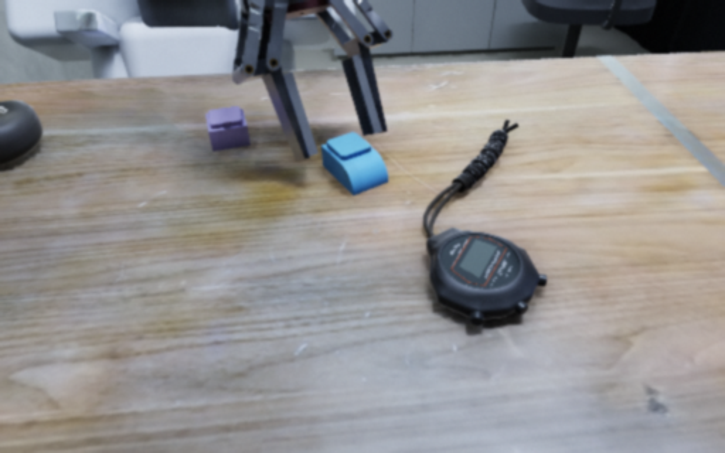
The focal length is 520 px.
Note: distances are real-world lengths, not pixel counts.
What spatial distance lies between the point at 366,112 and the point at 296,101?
63 millimetres

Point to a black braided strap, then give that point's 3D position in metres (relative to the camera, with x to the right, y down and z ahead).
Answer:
[486,157], at (0.095, -0.052, 0.395)

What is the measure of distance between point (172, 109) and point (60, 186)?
0.13 m

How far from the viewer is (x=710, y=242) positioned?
34.1cm

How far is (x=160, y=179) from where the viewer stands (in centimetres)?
40.4

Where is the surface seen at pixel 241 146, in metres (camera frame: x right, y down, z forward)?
(-0.103, -0.068, 0.438)

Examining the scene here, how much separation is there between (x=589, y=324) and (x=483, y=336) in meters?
0.06

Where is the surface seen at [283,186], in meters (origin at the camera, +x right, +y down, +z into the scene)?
(-0.060, -0.031, 0.395)

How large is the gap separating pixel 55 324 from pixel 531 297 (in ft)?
0.90

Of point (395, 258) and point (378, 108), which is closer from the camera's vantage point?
point (395, 258)

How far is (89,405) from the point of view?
257mm

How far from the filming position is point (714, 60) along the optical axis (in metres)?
0.56

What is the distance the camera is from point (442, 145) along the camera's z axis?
1.431 ft

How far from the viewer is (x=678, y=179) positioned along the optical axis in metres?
0.40

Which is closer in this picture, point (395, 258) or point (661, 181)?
point (395, 258)

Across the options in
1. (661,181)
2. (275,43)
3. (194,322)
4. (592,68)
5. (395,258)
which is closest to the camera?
(194,322)

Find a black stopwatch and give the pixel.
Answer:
(458, 278)

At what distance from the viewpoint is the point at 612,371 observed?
26.8cm

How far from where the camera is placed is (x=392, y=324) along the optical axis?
29.3 cm
